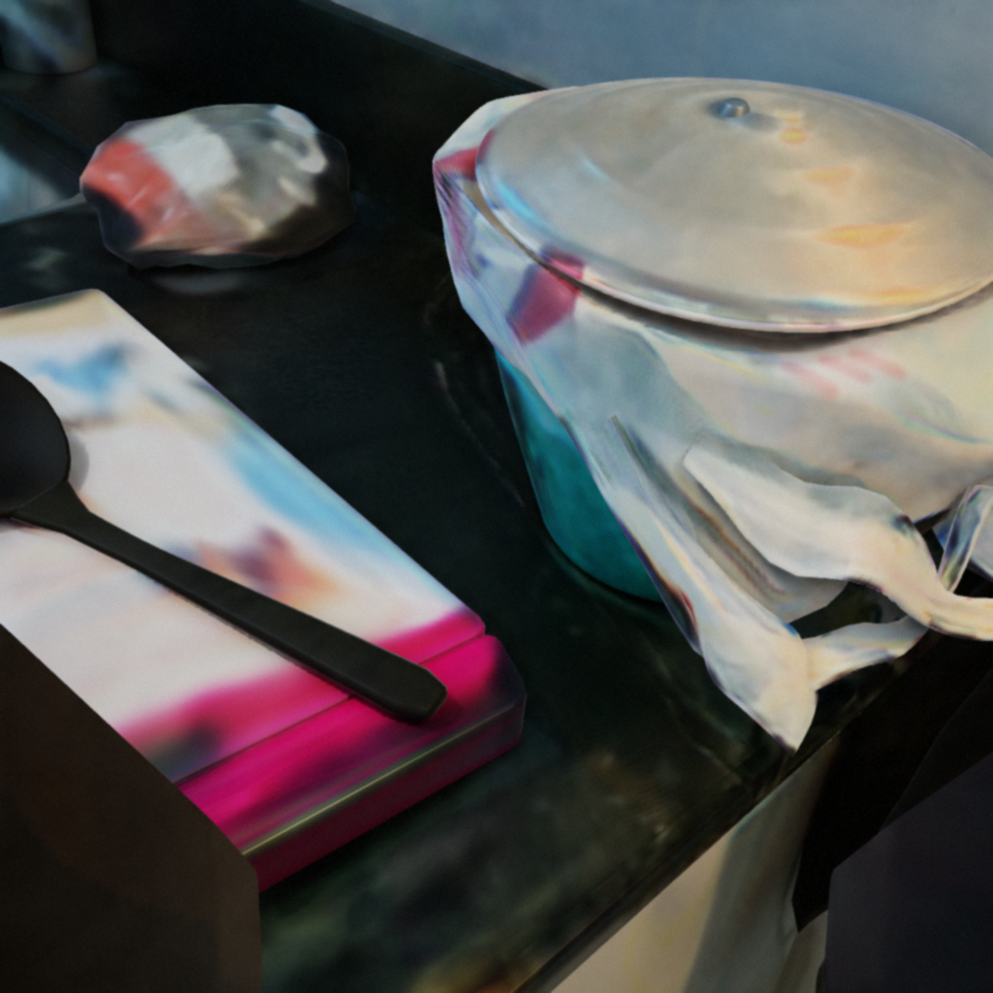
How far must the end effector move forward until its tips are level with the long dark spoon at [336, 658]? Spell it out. two hundred sixty-three millimetres
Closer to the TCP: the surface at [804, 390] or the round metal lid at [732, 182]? the surface at [804, 390]
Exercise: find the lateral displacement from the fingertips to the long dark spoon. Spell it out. fifty-seven millimetres to the left
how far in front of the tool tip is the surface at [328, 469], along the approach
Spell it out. four hundred four millimetres
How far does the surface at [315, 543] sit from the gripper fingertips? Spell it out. three hundred thirty-seven millimetres
